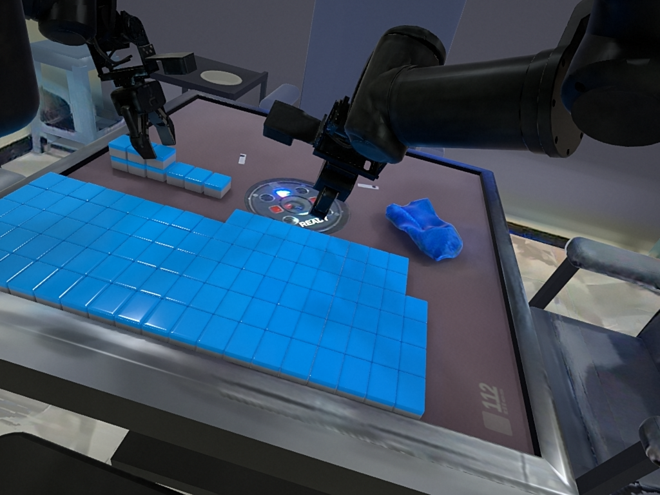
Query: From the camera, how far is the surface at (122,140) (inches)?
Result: 33.4 inches
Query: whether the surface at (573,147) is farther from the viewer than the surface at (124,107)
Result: nope
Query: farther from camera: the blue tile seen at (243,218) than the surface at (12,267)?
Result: yep
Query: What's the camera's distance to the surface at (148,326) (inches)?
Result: 21.1 inches
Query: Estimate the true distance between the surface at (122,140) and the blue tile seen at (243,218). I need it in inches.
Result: 12.4 inches
